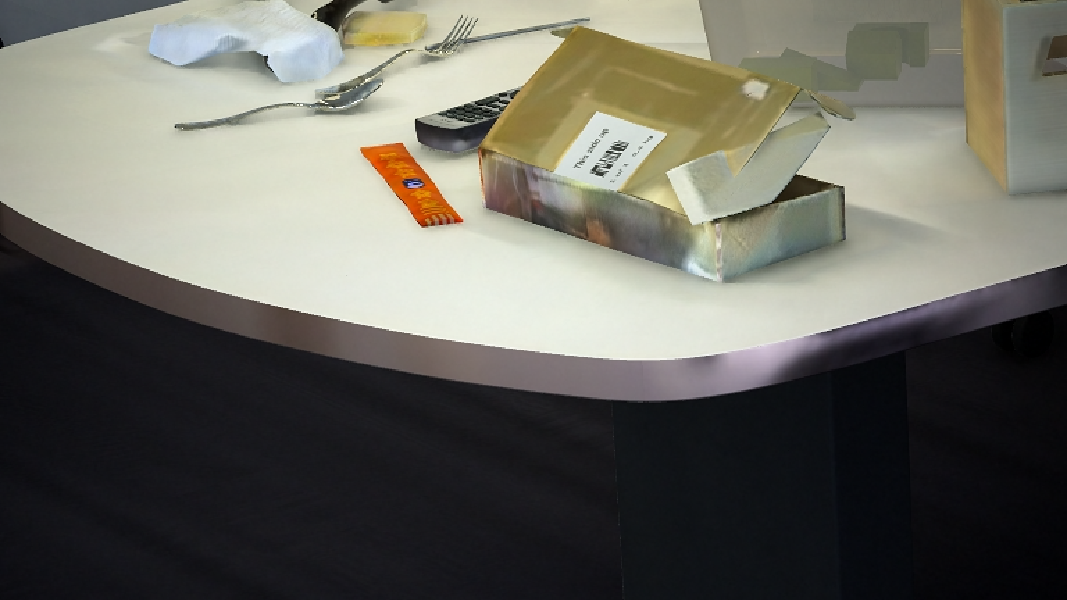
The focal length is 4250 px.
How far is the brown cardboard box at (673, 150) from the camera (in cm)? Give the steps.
Physical size ≈ 15.2 cm
Opposite edges: (641, 258), (702, 58)
Apparent size = √((702 − 641)² + (258 − 58)²) = 209 px
Depth = focal length × physical size / apparent size = 4250 × 15.2 / 209 = 309.1 cm
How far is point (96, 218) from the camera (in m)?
3.12
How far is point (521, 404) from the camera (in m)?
4.88
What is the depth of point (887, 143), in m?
3.17
